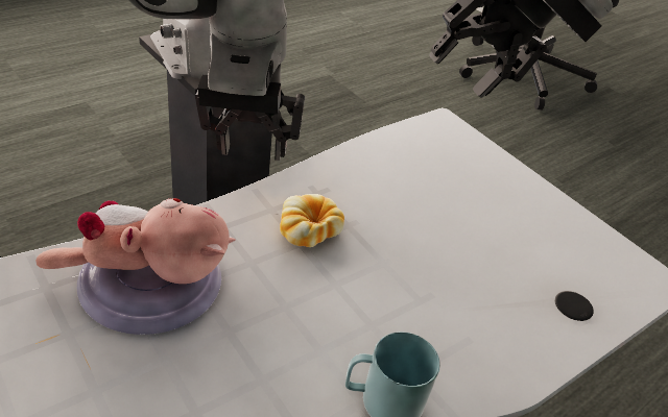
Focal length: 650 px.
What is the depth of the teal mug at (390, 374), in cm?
76.3
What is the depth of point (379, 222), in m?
1.063
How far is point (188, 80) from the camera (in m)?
1.079
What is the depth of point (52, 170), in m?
2.122
